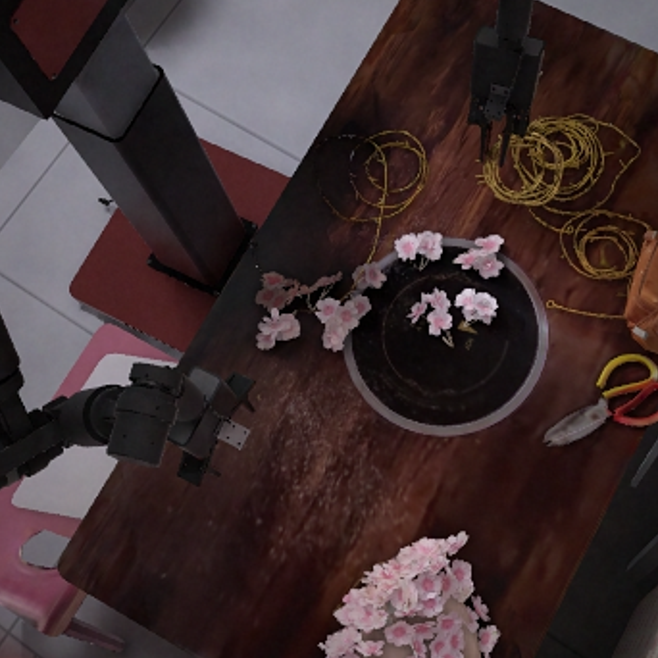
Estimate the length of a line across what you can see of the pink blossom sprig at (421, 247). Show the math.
Real span: about 7.0 cm
Endpoints: (402, 259), (440, 236)
Apparent span = sqrt((440 - 402)^2 + (259 - 236)^2) = 44 px
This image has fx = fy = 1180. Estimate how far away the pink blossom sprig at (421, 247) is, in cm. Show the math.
Distance = focal length * real span / apparent span = 1180 * 7.0 / 44 = 187.7 cm
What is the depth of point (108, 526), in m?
1.75
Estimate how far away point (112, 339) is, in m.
2.25
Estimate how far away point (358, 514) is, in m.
1.72
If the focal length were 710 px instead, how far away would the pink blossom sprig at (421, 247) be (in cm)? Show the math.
Distance = focal length * real span / apparent span = 710 * 7.0 / 44 = 113.0 cm
